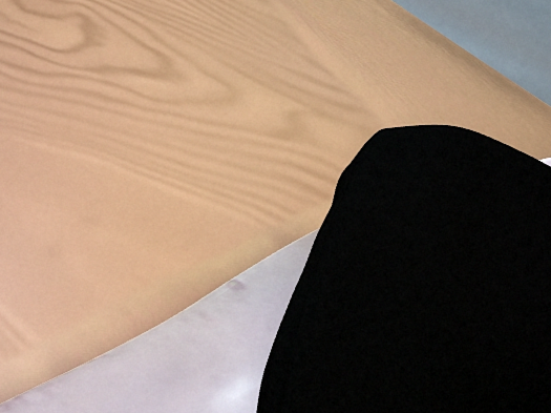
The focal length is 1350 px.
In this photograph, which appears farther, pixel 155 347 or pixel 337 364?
pixel 155 347

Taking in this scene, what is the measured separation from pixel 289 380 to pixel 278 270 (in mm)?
115

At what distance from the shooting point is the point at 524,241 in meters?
0.553

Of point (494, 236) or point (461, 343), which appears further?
point (494, 236)

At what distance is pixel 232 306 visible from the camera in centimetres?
60.0

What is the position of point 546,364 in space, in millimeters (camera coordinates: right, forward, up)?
(102, 506, -59)

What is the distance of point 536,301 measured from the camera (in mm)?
529

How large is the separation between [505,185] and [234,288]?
0.424 ft

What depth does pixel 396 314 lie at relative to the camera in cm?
52.6

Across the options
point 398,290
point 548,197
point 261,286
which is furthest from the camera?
point 261,286

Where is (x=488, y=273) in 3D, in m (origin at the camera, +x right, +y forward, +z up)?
(0.086, 0.542, -0.027)

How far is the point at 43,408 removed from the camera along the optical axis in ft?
1.813

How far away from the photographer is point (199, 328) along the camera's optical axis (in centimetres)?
59.1

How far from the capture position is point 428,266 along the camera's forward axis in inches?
21.36

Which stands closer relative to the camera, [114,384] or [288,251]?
[114,384]

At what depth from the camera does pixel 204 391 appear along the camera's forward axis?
1.881 ft

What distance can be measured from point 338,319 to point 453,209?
77mm

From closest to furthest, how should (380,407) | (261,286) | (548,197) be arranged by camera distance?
(380,407)
(548,197)
(261,286)

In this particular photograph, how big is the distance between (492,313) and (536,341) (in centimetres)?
2.1

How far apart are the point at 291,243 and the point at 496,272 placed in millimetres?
120

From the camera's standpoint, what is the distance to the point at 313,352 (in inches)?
20.19

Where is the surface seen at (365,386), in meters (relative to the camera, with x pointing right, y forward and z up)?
(0.034, 0.501, -0.067)

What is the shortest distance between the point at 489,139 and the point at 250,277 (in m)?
0.124
